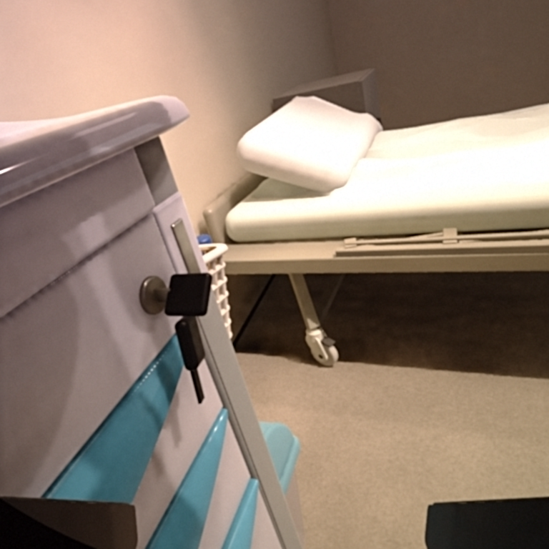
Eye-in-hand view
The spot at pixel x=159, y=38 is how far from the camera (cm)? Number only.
128.9
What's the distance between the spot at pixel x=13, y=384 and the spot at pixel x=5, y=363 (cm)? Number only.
0.9
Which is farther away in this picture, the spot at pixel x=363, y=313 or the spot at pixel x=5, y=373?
spot at pixel x=363, y=313
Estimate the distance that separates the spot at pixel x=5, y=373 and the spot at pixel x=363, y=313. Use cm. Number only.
155.0
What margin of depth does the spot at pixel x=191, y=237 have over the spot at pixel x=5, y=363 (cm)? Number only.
11.9
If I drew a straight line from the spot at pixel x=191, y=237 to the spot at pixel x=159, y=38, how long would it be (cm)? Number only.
126.3
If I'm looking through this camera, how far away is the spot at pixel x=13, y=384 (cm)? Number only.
16.0
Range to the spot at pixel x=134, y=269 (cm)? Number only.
22.3
